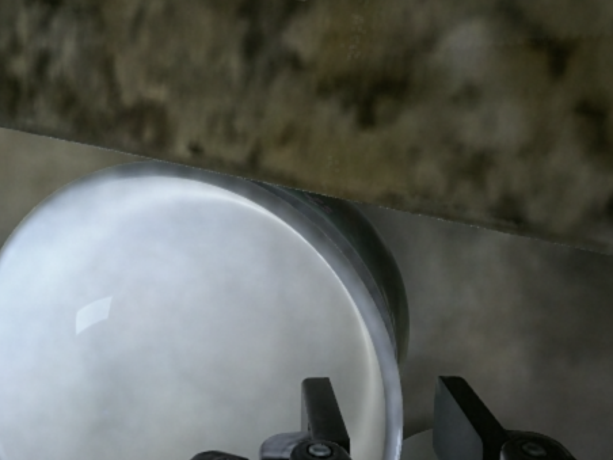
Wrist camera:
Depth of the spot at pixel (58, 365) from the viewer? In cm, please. I'd say 20.1cm.
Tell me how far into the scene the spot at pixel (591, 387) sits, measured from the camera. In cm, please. It's about 25.2cm away.
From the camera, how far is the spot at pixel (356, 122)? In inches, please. Estimated at 3.6in.
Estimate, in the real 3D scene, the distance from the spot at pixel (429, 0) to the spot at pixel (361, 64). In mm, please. The distance is about 12mm.
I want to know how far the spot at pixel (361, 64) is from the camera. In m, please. Around 0.089m.
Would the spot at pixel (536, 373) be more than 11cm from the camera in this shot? yes
